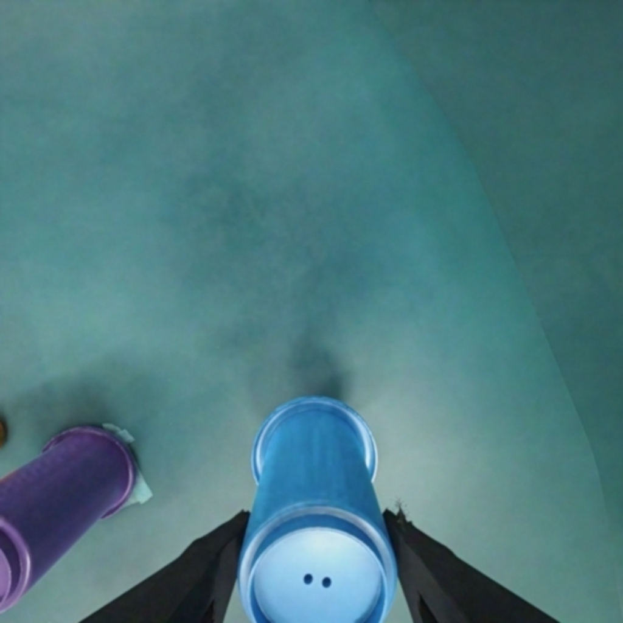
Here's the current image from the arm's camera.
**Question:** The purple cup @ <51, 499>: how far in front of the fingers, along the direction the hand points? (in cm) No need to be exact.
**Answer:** ~4cm.

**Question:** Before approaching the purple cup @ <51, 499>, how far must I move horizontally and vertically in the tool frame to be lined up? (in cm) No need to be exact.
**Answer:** Left: 15cm; down: 2cm.

